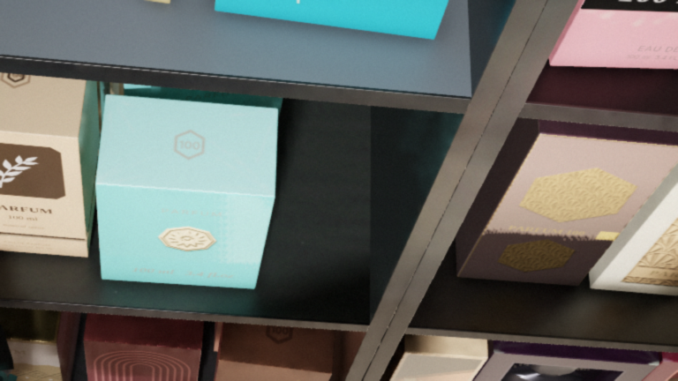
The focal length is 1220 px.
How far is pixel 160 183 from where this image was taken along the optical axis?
2.179 feet

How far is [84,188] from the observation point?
0.71 meters

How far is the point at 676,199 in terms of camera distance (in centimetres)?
70.0

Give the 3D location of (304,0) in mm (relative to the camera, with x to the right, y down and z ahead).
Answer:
(-15, -83, 533)

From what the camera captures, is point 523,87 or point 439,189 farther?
point 439,189

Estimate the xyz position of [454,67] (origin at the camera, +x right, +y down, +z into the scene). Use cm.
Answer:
(5.2, -5.5, 54.9)

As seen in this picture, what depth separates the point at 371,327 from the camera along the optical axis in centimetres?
78.8

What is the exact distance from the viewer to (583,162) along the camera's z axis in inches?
26.19

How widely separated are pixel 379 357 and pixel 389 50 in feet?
1.10

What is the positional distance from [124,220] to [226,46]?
193mm

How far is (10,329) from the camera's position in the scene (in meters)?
0.88

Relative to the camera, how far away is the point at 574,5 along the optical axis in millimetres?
479

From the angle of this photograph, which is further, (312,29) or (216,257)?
(216,257)

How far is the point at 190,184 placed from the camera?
2.186 ft

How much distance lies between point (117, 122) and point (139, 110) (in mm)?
14

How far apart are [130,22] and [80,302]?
0.28 meters

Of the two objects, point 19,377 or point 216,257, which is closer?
point 216,257
